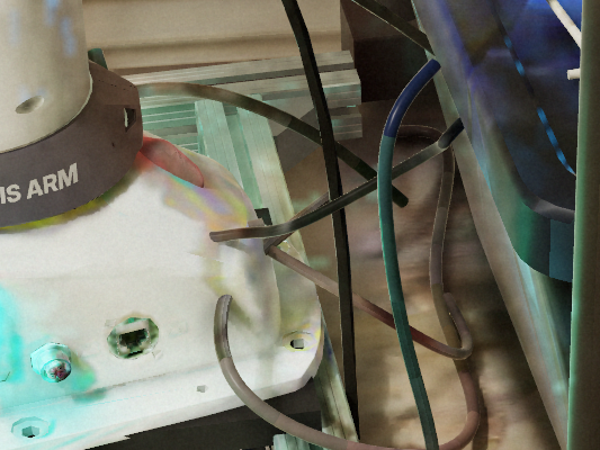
I want to know how far the surface at (x=116, y=225) is from the camera. In centimetres, please. No need to be exact. about 104 cm
I want to know how far the surface at (x=494, y=444) is from the camera. In centimetres, please. No need to be exact. about 112 cm
I want to know how far the surface at (x=295, y=284) is from the camera. In centimetres, please. No need to be exact. about 114 cm
I want to know how far the surface at (x=288, y=93) is from the camera. In centimetres, please. No need to be exact. about 133 cm
I want to know how far the surface at (x=72, y=23) is from the camera. In centimetres, please. No need to be exact. about 101 cm
I want to know how far the surface at (x=28, y=416) is from the camera. In centimetres, please. No need to be exact. about 106 cm
how far the surface at (x=295, y=284) from the surface at (x=72, y=23)
In centimetres, please. No need to be exact. about 20 cm
At what distance from the camera does the surface at (x=555, y=318) appear? In centimetres, please. No need to be exact. about 91 cm
